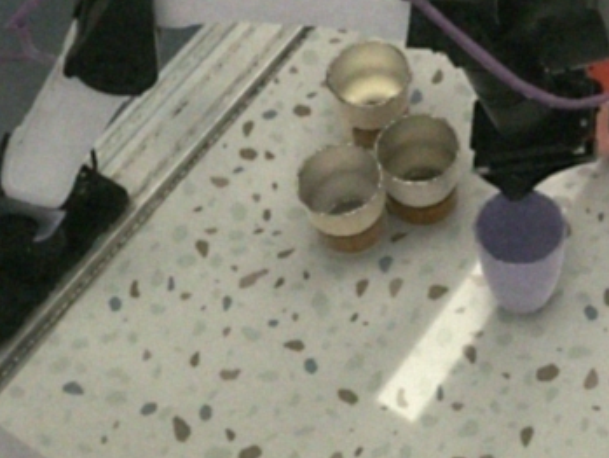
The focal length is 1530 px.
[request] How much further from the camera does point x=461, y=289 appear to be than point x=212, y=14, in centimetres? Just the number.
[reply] 29
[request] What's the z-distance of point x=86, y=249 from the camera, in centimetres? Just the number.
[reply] 145
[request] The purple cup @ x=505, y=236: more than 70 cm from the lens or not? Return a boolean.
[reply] true
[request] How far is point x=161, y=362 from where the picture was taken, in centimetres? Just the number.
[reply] 138
